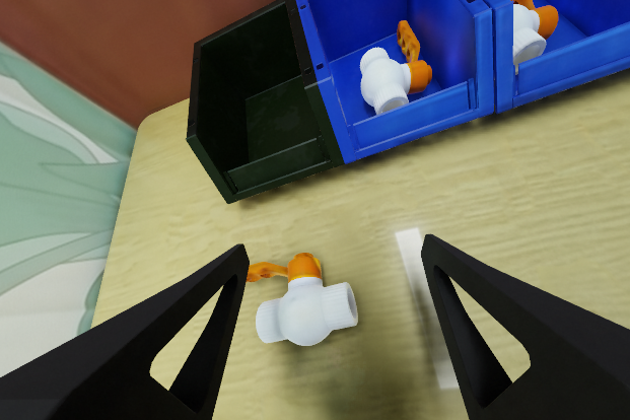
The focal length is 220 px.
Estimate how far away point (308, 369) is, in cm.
17.4
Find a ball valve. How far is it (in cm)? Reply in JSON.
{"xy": [376, 67], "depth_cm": 20.2}
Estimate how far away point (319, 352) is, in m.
0.176
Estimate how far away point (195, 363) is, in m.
0.087
